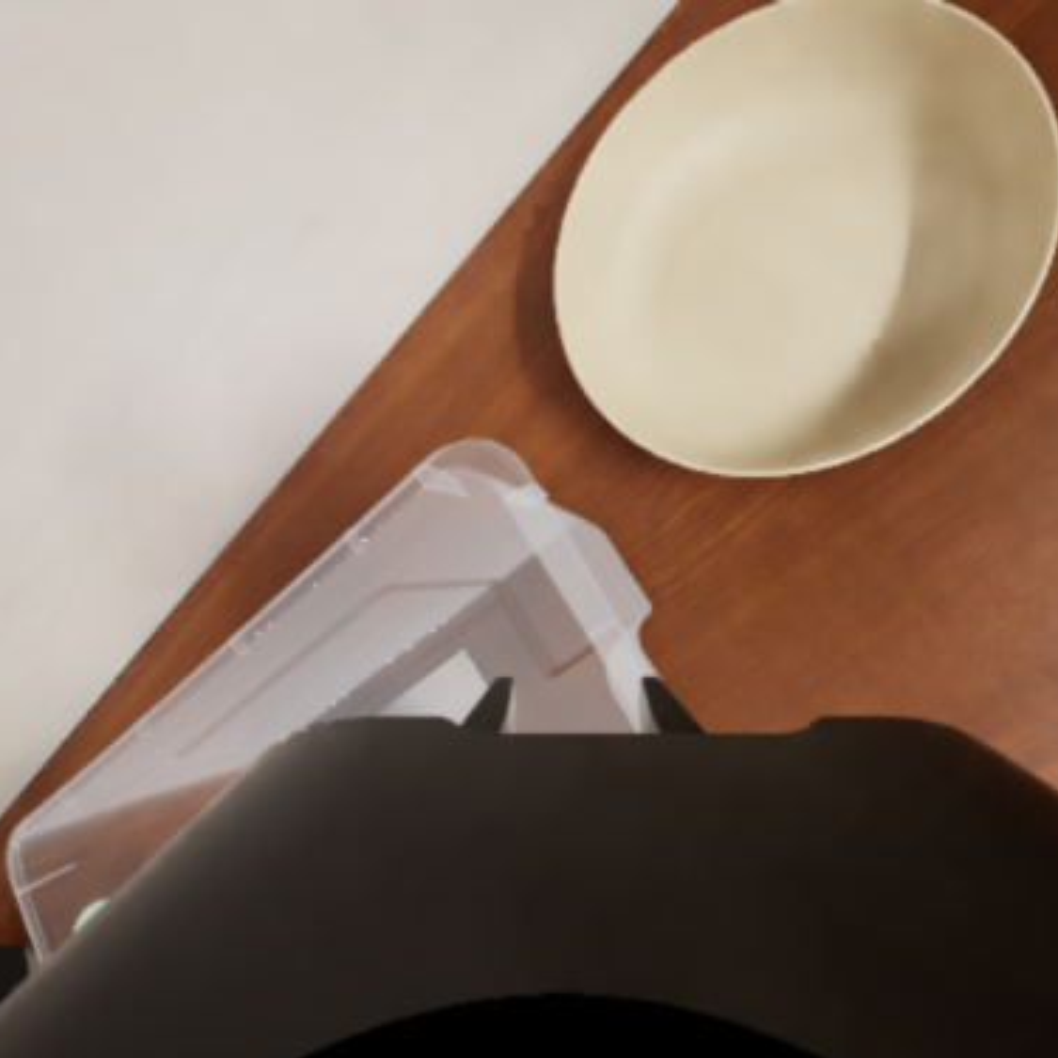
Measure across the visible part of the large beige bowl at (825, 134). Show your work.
Real size ≈ 20.2 cm
Edges: (653, 76), (966, 389)
Size in pixels = sqrt((966 - 653)^2 + (389 - 76)^2) = 443 px
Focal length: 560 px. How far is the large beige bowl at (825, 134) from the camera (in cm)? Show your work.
Depth = focal length * real size / size in pixels = 560 * 20.2 / 443 = 25.5 cm
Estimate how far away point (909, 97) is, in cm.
24.5
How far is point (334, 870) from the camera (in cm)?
1.9
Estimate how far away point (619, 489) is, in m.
0.319
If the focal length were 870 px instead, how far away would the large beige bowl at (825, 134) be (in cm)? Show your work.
Depth = focal length * real size / size in pixels = 870 * 20.2 / 443 = 39.7 cm
